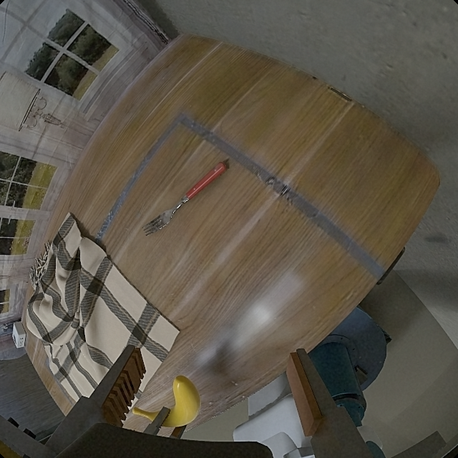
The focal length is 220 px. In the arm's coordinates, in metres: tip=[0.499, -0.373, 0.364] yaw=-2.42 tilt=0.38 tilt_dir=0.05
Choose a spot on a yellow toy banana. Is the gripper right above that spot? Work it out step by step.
Yellow toy banana: at (187, 403)
Going straight down, the gripper lands at: (274, 279)
Offset right in the picture: about -0.090 m
Offset up in the picture: about -0.154 m
Picture right, in the arm's axes = (cos(yaw), sin(yaw)) = (cos(-2.42), sin(-2.42)) = (-0.751, -0.661)
Picture up, in the arm's axes = (-sin(yaw), cos(yaw)) = (0.661, -0.751)
Move = offset right * picture right + offset up * picture up = -0.090 * (-0.751, -0.661) + (-0.154) * (0.661, -0.751) = (-0.034, 0.175) m
New position = tip + move = (0.499, -0.373) + (-0.034, 0.175) = (0.465, -0.198) m
Length of the move = sqrt((-0.034)^2 + 0.175^2) = 0.178 m
Lined up (within 0.02 m)? 0.178 >= 0.02, so no
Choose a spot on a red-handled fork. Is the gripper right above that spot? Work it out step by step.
Red-handled fork: at (193, 190)
Going straight down, the gripper lands at: (274, 279)
Offset right in the picture: about -0.137 m
Offset up in the picture: about 0.150 m
Picture right, in the arm's axes = (cos(yaw), sin(yaw)) = (cos(-2.42), sin(-2.42)) = (-0.751, -0.661)
Picture up, in the arm's axes = (-sin(yaw), cos(yaw)) = (0.661, -0.751)
Move = offset right * picture right + offset up * picture up = -0.137 * (-0.751, -0.661) + 0.150 * (0.661, -0.751) = (0.202, -0.022) m
New position = tip + move = (0.499, -0.373) + (0.202, -0.022) = (0.701, -0.395) m
Length of the move = sqrt(0.202^2 + (-0.022)^2) = 0.203 m
Lined up (within 0.02 m)? 0.203 >= 0.02, so no
